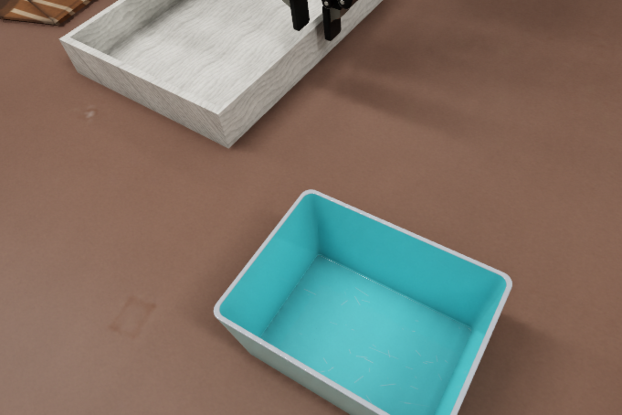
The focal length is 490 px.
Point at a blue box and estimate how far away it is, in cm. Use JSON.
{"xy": [381, 294], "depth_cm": 36.4}
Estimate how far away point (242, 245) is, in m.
0.40
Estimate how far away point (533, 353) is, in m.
0.33
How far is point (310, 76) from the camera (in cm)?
52.1
